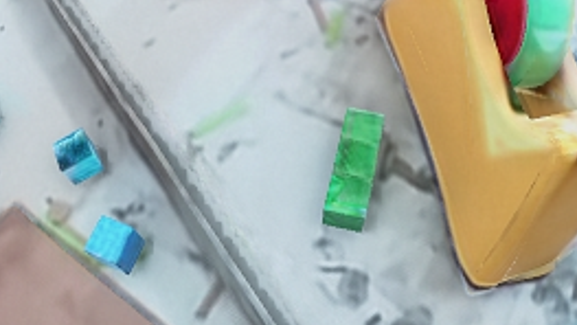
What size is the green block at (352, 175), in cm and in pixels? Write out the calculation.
Actual size ≈ 6.2 cm
Edges: (341, 228), (367, 111)
Apparent size = √((367 − 341)² + (228 − 111)²) = 120 px
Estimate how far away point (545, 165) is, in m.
0.145
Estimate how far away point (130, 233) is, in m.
0.225
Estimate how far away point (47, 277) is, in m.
0.237
